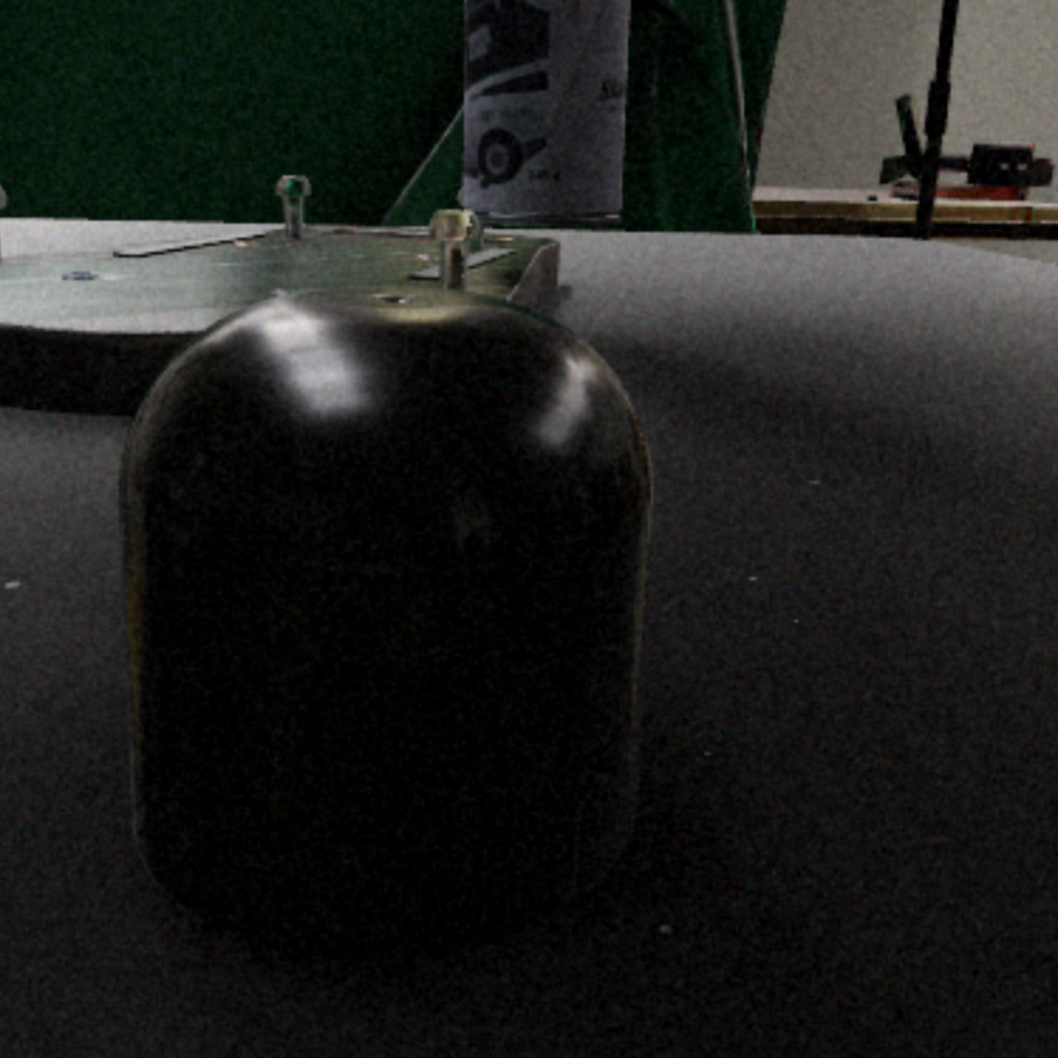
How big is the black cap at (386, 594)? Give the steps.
Real span ≈ 5.8 cm
Edges: (386, 286), (386, 961)
Span in the image = 961 - 286 = 675 px
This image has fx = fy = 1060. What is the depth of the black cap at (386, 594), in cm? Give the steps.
Distance = focal length * real span / span in the image = 1060 * 5.8 / 675 = 9.1 cm
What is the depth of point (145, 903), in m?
0.10
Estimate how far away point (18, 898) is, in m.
0.10
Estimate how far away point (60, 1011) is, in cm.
8.4
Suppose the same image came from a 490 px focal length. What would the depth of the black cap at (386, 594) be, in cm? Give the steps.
Distance = focal length * real span / span in the image = 490 * 5.8 / 675 = 4.2 cm
